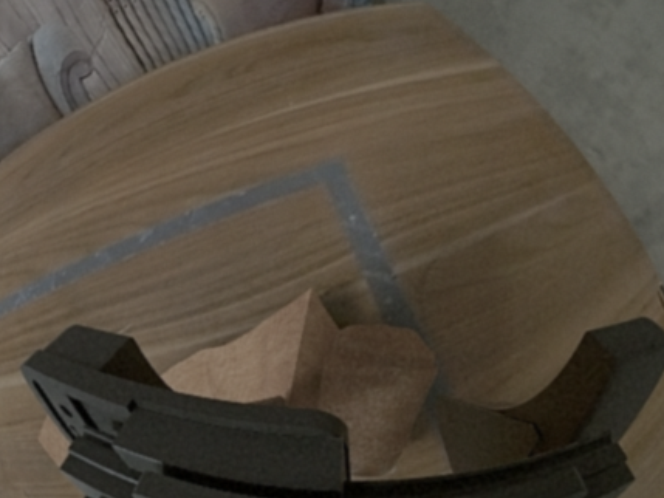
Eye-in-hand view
Pixel 513,381: left or right of the hand?
Confirmed: right.
find the forward offset of pixel 472,126 from the fingertips along the approach axis
I need it in mm.
173 millimetres more.
the move, not forward, that aims the claw at pixel 472,126 in mm?
Needs 100 millimetres right and 127 millimetres up to point at pixel 472,126.
What move in the plane at right angles to the fingers makes the tool tip face pixel 186,201 head-on in mm?
138 millimetres left and 71 millimetres up should do it.
